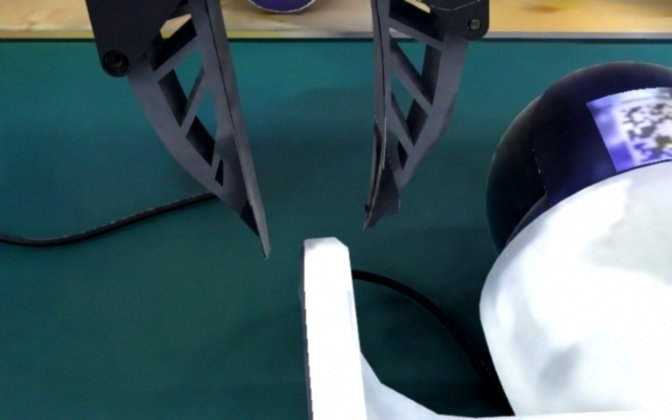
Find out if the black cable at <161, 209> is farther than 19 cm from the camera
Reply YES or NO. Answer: YES
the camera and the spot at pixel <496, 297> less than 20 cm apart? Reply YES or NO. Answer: NO
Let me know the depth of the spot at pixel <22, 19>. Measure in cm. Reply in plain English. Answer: I'd estimate 47.8 cm.
